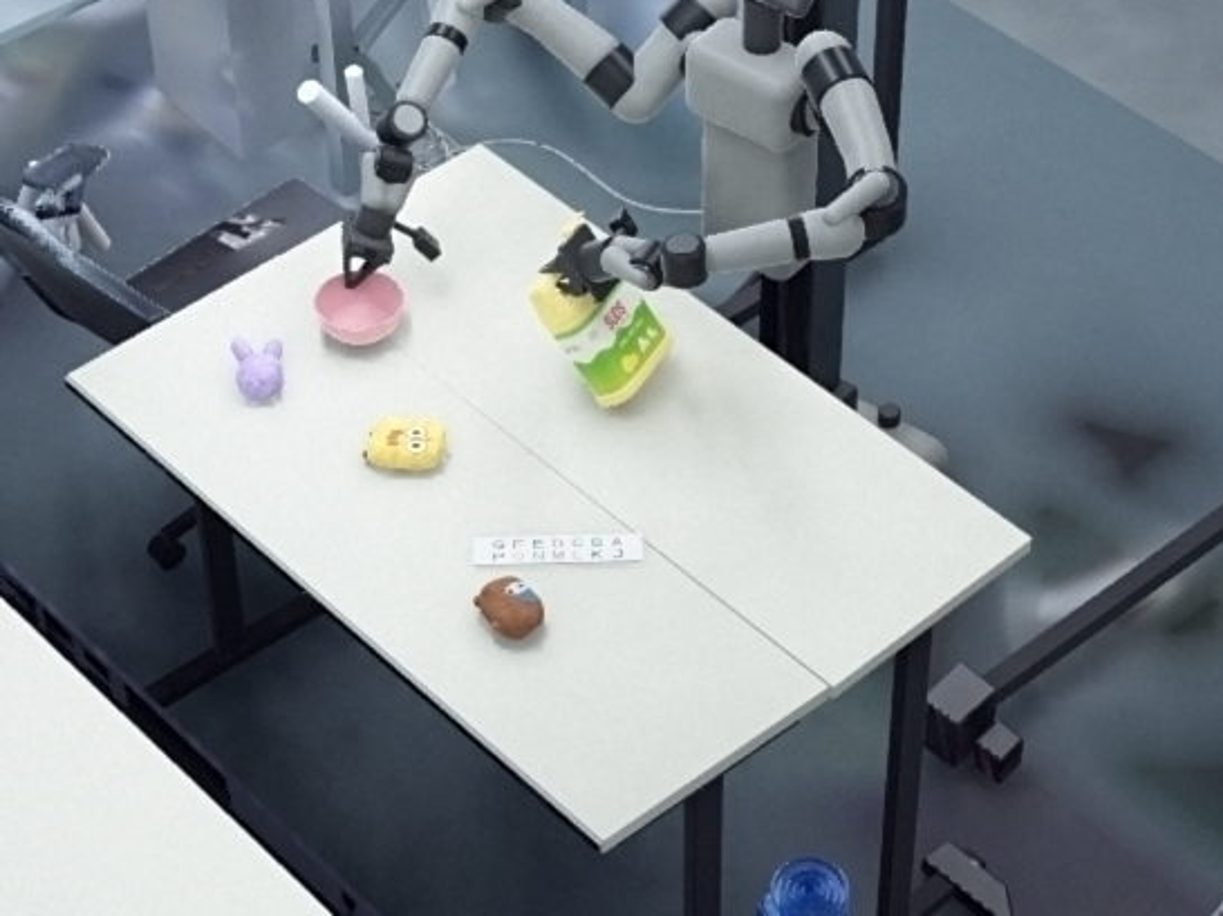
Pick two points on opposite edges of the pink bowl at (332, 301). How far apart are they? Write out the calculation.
Real size ≈ 12.8 cm
Edges: (316, 311), (402, 305)
Size in pixels = √((402 − 316)² + (311 − 305)²) = 86 px
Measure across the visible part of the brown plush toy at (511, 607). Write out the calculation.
Real size ≈ 9.1 cm
Edges: (490, 581), (531, 631)
Size in pixels = √((531 − 490)² + (631 − 581)²) = 65 px
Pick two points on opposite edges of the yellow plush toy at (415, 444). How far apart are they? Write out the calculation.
Real size ≈ 11.0 cm
Edges: (367, 444), (445, 444)
Size in pixels = 445 − 367 = 78 px
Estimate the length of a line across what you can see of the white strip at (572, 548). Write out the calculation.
Real size ≈ 23.3 cm
Edges: (472, 551), (642, 547)
Size in pixels = √((642 − 472)² + (551 − 547)²) = 170 px
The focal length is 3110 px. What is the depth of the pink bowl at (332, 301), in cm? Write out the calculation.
Depth = focal length × real size / size in pixels = 3110 × 12.8 / 86 = 462.9 cm
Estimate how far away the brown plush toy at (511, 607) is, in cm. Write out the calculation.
Depth = focal length × real size / size in pixels = 3110 × 9.1 / 65 = 435.4 cm
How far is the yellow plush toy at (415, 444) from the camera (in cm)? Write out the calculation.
Depth = focal length × real size / size in pixels = 3110 × 11.0 / 78 = 438.6 cm
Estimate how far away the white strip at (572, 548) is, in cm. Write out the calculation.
Depth = focal length × real size / size in pixels = 3110 × 23.3 / 170 = 426.3 cm
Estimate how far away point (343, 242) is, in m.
4.607
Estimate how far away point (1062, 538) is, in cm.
534.7
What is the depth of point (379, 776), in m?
4.935
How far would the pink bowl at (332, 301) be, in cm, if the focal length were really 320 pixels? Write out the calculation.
Depth = focal length × real size / size in pixels = 320 × 12.8 / 86 = 47.6 cm
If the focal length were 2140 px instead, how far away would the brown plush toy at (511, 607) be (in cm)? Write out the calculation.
Depth = focal length × real size / size in pixels = 2140 × 9.1 / 65 = 299.6 cm
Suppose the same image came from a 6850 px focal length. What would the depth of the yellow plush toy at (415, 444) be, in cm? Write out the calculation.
Depth = focal length × real size / size in pixels = 6850 × 11.0 / 78 = 966.0 cm
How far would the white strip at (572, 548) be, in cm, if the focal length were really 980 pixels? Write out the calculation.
Depth = focal length × real size / size in pixels = 980 × 23.3 / 170 = 134.3 cm
